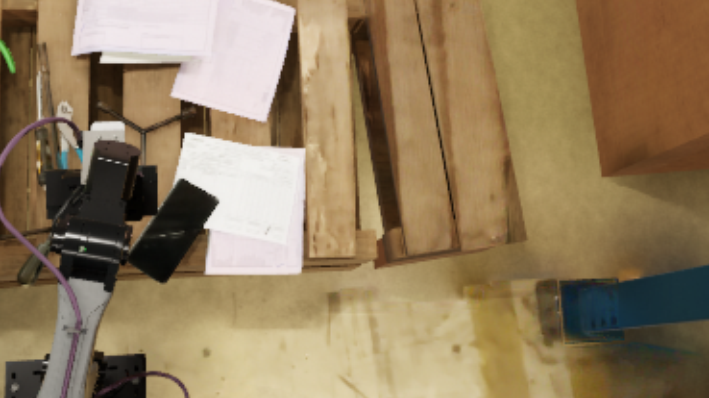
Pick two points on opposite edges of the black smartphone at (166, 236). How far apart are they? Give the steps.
True span ≈ 16.2 cm
Endpoints: (143, 272), (199, 188)
Apparent span = sqrt((199 - 143)^2 + (272 - 188)^2) = 101 px
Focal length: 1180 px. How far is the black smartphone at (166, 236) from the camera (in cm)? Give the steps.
Depth = focal length * true span / apparent span = 1180 * 16.2 / 101 = 189.3 cm
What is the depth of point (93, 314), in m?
1.353
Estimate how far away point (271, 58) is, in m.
2.037
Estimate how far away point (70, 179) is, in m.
1.505
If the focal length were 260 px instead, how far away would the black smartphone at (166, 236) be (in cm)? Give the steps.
Depth = focal length * true span / apparent span = 260 * 16.2 / 101 = 41.7 cm
